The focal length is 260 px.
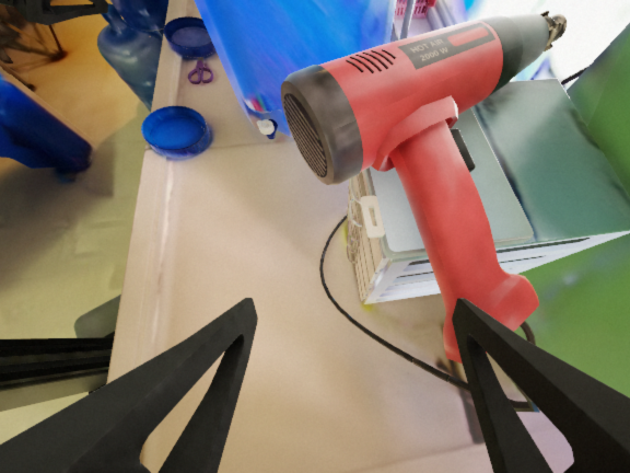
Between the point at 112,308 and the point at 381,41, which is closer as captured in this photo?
the point at 381,41

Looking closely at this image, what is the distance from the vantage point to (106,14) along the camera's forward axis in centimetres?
114.1

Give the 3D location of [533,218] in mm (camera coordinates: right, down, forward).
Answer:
(179, -15, 180)

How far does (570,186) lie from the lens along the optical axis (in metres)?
0.186

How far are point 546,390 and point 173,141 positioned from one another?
2.232 ft

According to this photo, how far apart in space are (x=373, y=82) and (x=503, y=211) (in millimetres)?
133

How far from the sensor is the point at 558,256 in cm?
24.2

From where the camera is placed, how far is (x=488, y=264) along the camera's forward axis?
13.2 cm

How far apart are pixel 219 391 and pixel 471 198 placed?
0.517ft

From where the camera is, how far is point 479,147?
196mm

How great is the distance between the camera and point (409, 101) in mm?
149

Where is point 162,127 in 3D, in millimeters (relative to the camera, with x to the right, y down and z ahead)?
(-308, -232, 609)

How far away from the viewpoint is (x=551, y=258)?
0.818ft

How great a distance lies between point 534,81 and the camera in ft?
0.759

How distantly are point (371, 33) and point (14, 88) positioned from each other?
1435 millimetres

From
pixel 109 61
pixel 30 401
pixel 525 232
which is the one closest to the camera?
pixel 525 232

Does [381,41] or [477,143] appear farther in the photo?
[381,41]
